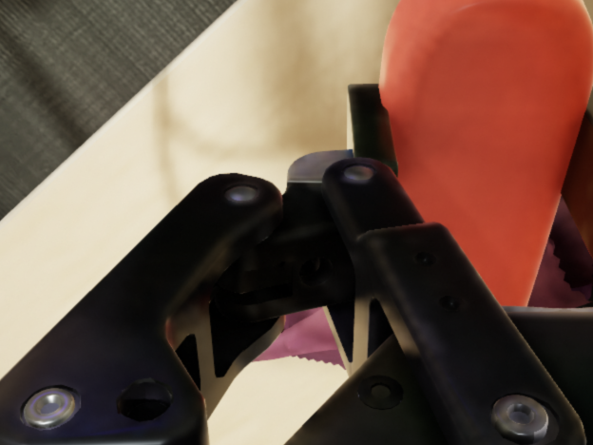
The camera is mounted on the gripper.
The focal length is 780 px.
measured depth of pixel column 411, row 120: 6 in
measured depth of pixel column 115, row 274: 4 in
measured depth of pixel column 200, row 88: 13 in
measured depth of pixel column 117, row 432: 3 in
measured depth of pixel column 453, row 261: 4 in
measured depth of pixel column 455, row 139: 6 in
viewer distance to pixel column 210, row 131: 13 in
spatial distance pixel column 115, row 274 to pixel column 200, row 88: 9 in
